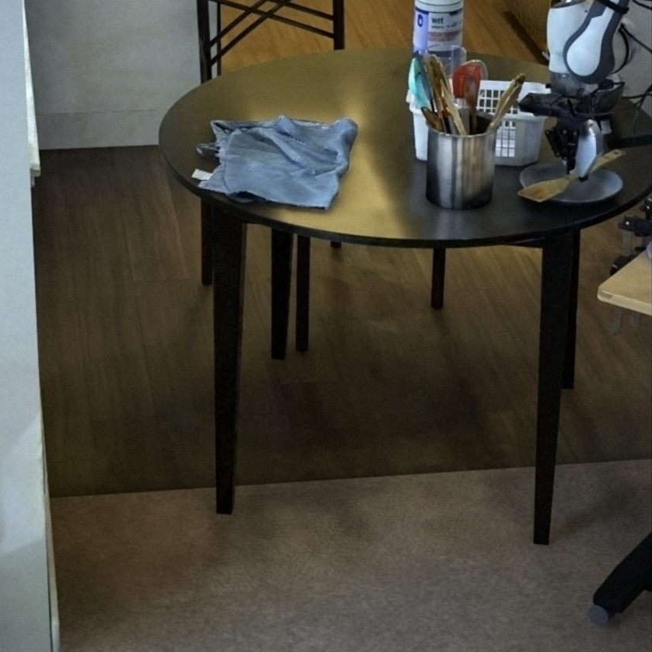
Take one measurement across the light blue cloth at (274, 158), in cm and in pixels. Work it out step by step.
Actual span: about 30.9 cm
Endpoints: (200, 153), (349, 164)
Span in the image = sqrt((349 - 200)^2 + (164 - 153)^2) = 149 px
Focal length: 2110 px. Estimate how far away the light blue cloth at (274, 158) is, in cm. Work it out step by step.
Distance from the camera = focal length * actual span / span in the image = 2110 * 30.9 / 149 = 437.6 cm
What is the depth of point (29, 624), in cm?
399.9
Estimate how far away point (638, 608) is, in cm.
419.4
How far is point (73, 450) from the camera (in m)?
4.74
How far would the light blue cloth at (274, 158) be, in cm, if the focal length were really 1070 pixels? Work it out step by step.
Distance from the camera = focal length * actual span / span in the image = 1070 * 30.9 / 149 = 221.9 cm
